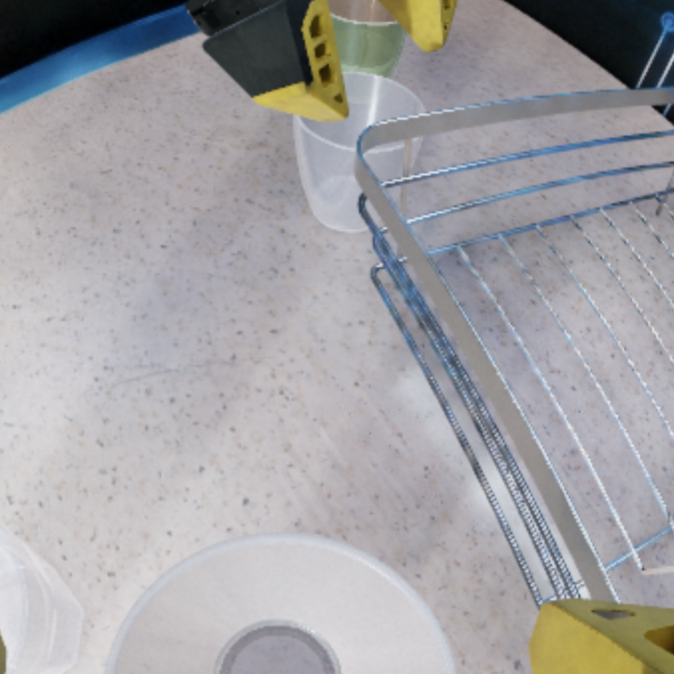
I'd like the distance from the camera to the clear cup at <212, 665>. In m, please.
0.221 metres.
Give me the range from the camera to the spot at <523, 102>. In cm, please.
That's 27.7 centimetres.
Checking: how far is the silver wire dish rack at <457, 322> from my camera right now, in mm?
Around 209 millimetres.
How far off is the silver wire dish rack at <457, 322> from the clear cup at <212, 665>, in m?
Just about 0.173 metres.
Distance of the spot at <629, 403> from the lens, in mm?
It's about 325 millimetres away.
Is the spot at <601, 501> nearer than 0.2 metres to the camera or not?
nope
